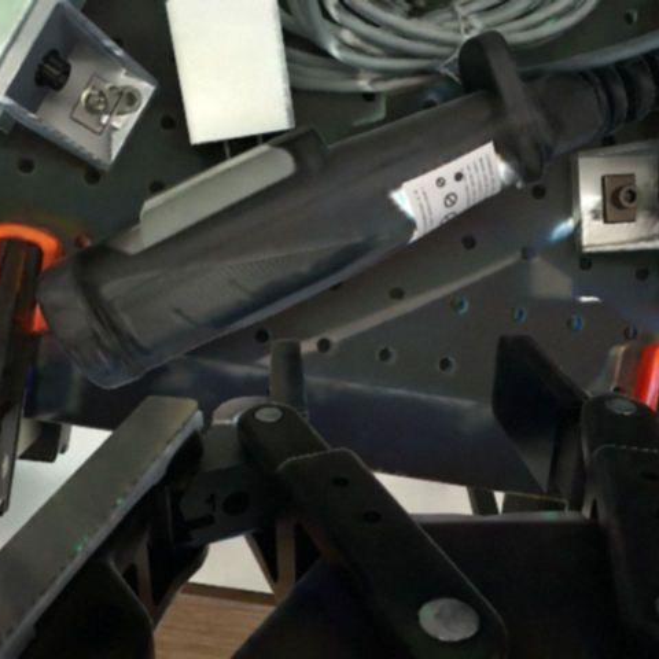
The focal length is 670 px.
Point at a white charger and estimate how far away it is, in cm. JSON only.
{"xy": [221, 39], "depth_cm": 22.8}
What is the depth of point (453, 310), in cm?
27.1
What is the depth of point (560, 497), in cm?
29.3
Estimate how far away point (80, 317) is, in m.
0.212
